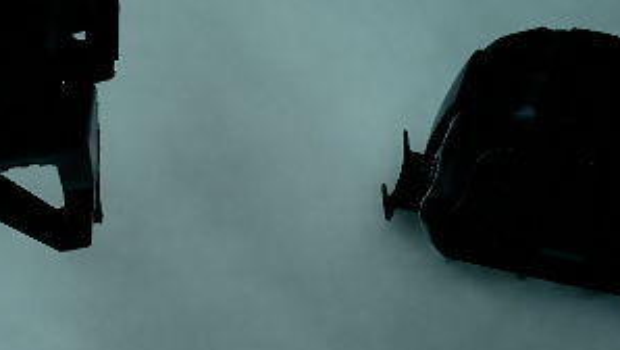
Please compute the straight-line distance between point [450, 338] and point [444, 269]. Use metres. Answer: 0.027 meters
Can you tell how far point [252, 159] is from the camera in metres? Answer: 0.938 meters
What is the depth value of point [450, 338] in metres? Answer: 0.881 meters
Find out if the black rounded gadget at [487, 194] is farther than 2 meters from the camera
(yes/no) Answer: no
